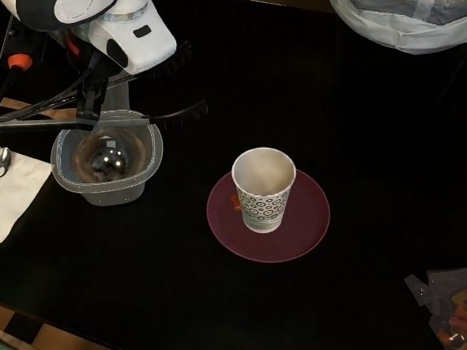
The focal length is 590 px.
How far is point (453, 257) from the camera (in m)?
0.85
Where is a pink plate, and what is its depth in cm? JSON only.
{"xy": [235, 235], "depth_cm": 90.2}
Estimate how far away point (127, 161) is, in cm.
100.1
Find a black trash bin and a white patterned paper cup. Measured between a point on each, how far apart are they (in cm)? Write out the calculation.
Black trash bin: at (383, 24), depth ≈ 84.1 cm
White patterned paper cup: at (257, 190), depth ≈ 91.6 cm
Difference in the image plane ≈ 29.0 cm
Depth difference = 91.6 - 84.1 = 7.5 cm
Straight-line distance = √(difference in the image plane² + depth difference²) = √(29.0² + 7.5²) = 30.0 cm
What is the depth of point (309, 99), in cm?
107.2
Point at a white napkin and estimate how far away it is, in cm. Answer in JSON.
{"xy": [25, 180], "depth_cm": 101.2}
